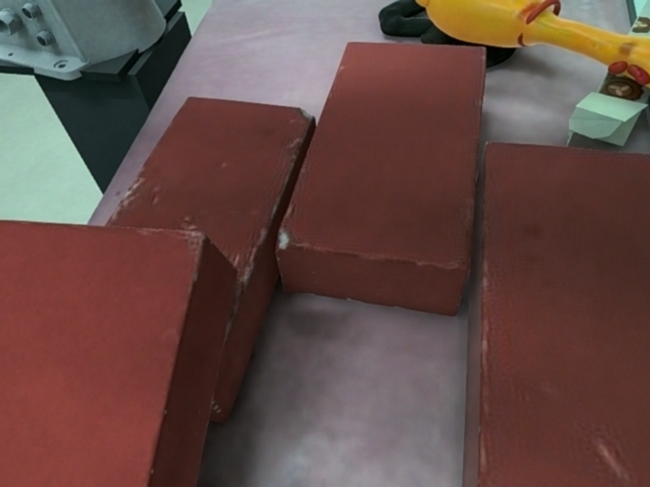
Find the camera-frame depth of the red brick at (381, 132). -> 37 cm.
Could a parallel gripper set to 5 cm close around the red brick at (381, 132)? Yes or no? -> No.
